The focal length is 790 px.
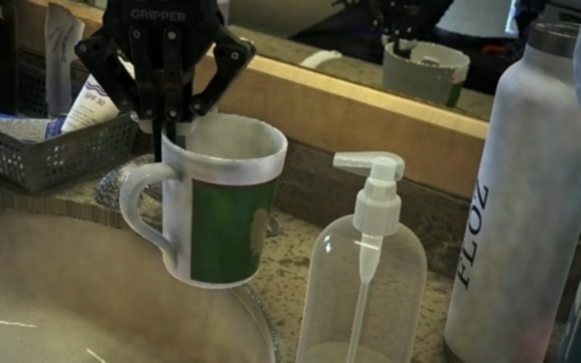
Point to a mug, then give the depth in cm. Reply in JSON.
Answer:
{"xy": [198, 220], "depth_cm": 55.9}

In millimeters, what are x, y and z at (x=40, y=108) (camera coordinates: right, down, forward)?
(-291, -85, 923)

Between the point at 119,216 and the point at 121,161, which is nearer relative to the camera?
the point at 119,216

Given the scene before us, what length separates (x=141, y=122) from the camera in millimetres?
578

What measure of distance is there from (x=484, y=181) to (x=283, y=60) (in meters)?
0.280

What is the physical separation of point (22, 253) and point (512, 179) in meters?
0.497

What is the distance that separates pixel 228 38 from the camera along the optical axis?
0.545 meters

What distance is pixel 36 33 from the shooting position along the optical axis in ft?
2.956

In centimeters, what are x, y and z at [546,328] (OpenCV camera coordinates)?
(17.8, 10.2, 55.5)

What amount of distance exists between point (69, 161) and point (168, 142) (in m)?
0.261

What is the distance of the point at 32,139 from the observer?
0.820 meters

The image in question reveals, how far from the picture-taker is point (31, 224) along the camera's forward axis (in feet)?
2.541

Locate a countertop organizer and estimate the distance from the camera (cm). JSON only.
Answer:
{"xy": [107, 157], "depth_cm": 82.4}

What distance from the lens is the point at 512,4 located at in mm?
616

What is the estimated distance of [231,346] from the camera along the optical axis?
2.266 ft

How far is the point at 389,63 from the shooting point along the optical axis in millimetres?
688

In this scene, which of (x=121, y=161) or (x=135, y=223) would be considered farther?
(x=121, y=161)

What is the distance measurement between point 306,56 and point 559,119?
0.300m

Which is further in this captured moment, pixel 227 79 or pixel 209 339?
pixel 209 339
